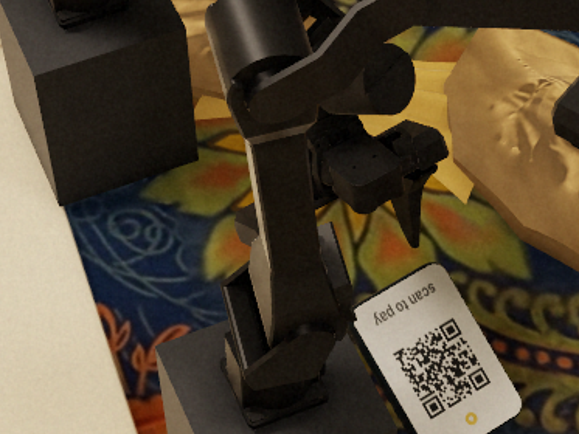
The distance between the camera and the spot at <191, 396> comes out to 1.38m.
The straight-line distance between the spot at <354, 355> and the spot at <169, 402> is 0.15m.
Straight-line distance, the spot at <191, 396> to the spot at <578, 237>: 0.45m.
